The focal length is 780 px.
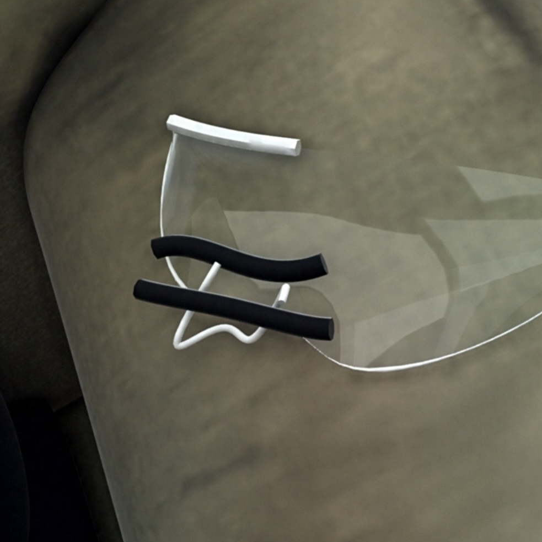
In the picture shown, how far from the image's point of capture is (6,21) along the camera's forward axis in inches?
12.10

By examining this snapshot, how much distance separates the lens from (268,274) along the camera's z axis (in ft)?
0.781

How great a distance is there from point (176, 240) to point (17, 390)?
27.2 centimetres

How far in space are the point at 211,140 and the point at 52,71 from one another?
104 mm

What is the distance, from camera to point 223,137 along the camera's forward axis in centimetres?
27.2

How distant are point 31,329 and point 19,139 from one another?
0.132 metres

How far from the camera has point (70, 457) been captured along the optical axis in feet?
1.591

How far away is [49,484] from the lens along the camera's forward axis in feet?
1.519

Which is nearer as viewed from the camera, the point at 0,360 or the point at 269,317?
the point at 269,317

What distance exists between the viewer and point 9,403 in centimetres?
48.6

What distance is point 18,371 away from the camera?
1.525 ft

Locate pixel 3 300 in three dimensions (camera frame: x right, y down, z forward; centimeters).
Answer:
(-14.2, 1.6, 41.4)

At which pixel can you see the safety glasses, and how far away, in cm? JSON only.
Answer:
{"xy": [405, 234], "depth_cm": 24.5}

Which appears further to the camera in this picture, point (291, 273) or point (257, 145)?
point (257, 145)

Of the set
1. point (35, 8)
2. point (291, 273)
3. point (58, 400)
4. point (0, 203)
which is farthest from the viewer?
point (58, 400)

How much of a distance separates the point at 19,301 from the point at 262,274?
22.7 centimetres

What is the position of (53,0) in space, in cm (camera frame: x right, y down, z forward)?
(-8.7, -10.8, 31.3)

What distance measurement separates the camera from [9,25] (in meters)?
0.309
